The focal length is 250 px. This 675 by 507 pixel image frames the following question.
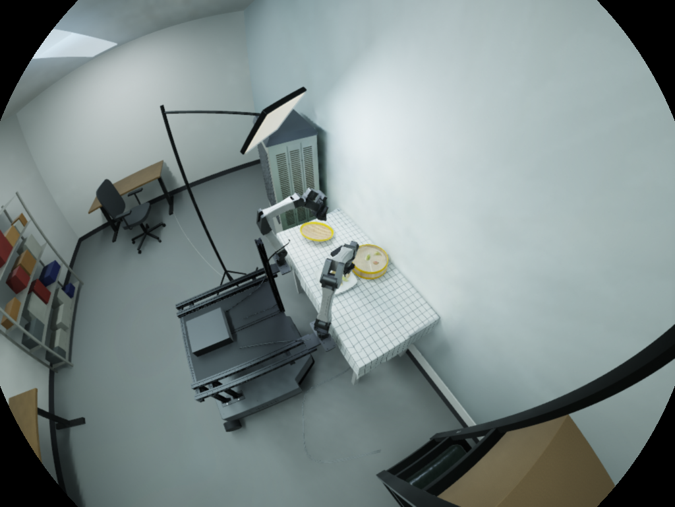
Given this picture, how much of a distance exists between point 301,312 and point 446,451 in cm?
170.5

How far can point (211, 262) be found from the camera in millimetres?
2726

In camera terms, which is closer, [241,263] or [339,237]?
[339,237]

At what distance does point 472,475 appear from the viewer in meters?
0.588

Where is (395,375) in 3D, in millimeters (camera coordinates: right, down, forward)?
(487, 1014, 1877)

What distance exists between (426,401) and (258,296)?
61.31 inches

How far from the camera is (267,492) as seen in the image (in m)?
1.189

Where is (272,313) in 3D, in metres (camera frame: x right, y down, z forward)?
(-0.401, 0.368, 1.478)

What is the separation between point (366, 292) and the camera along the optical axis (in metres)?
1.568

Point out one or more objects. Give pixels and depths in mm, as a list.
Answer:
- round steamer basket (369,276): 1619 mm
- checked tablecloth (383,309): 1480 mm
- round woven bamboo tray (320,234): 1917 mm

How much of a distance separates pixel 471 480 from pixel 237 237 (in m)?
3.196

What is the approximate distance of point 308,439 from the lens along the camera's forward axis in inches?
59.83

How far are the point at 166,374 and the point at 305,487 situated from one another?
62.12 inches

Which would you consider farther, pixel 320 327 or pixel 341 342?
pixel 341 342

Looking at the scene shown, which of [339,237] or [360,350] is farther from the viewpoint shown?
[339,237]

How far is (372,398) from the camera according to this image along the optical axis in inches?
68.88

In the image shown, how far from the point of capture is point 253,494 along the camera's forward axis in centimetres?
116.6

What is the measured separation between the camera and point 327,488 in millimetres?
1245
